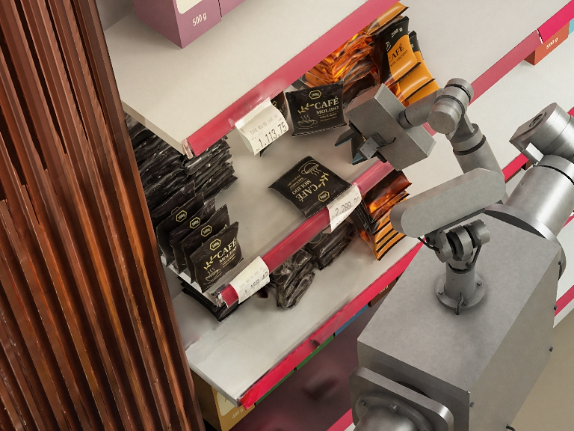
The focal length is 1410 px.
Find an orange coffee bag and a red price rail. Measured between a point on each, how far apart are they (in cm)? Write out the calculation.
Orange coffee bag: pixel (386, 49), depth ≈ 280.8 cm
Red price rail: pixel (280, 254), depth ≈ 265.2 cm
Offset in the image plane ≈ 45.5 cm
Depth offset = 280.8 - 265.2 = 15.6 cm
Straight-line distance = sqrt(offset in the image plane^2 + depth offset^2) = sqrt(45.5^2 + 15.6^2) = 48.1 cm
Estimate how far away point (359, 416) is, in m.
1.977
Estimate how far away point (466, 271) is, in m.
1.900
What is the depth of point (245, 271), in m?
2.605
